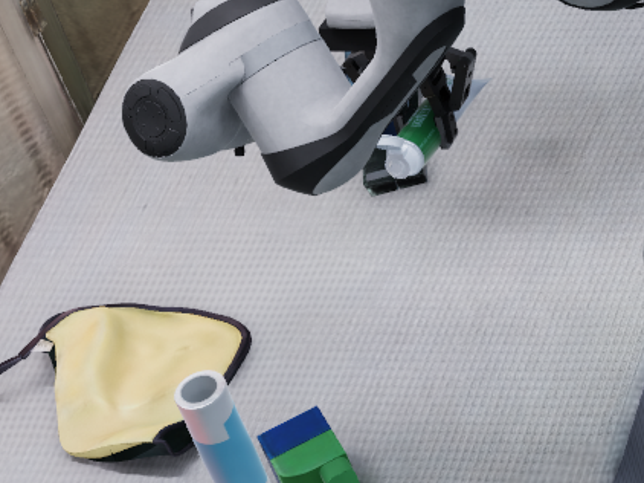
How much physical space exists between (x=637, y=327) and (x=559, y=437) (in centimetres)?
14.5

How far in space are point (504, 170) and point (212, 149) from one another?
62.0 cm

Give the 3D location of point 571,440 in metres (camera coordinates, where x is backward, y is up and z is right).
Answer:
(-4.125, -0.183, 0.229)

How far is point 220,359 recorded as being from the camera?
14.270 feet

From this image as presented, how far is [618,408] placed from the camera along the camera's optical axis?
4.135 metres

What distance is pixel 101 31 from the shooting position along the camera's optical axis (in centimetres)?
531.8

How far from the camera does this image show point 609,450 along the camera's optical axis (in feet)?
13.455

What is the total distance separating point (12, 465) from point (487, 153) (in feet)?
1.861

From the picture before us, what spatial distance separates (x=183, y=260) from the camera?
176.63 inches

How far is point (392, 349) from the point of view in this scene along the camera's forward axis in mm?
4298

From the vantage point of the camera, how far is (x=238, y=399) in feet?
14.152

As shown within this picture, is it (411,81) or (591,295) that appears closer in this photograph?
(411,81)

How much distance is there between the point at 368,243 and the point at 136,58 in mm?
451

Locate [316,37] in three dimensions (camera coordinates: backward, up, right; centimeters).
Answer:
(-384.8, 17.5, -0.5)

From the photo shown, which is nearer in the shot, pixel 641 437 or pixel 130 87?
pixel 130 87

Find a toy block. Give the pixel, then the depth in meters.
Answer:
(313, 418), 4.170 meters

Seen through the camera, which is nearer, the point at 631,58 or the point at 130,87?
the point at 130,87

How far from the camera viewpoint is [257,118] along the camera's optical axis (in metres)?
3.831
